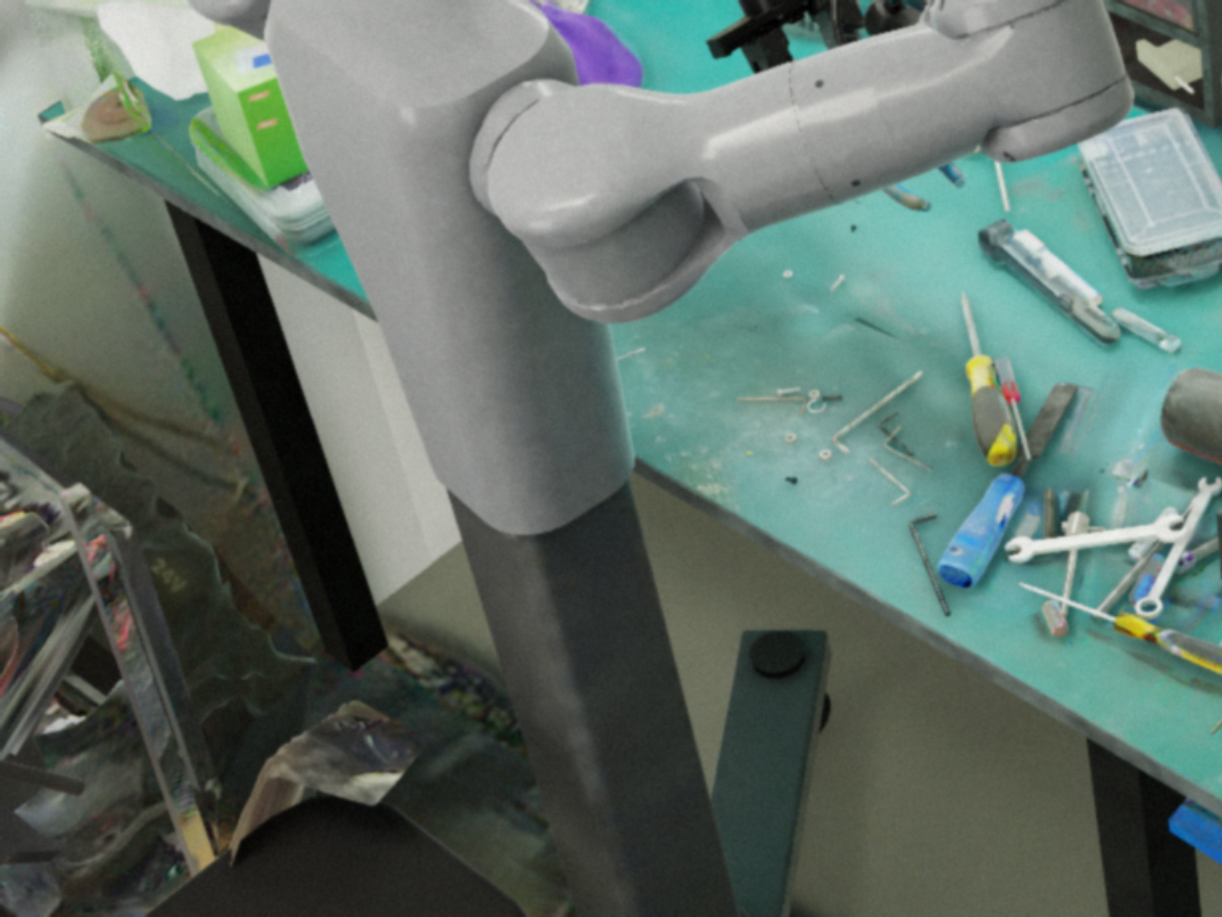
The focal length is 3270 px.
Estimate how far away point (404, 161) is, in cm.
208.8
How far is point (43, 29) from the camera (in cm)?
291.8
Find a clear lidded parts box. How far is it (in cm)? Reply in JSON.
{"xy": [1144, 199], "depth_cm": 259.6}
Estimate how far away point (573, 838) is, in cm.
268.0
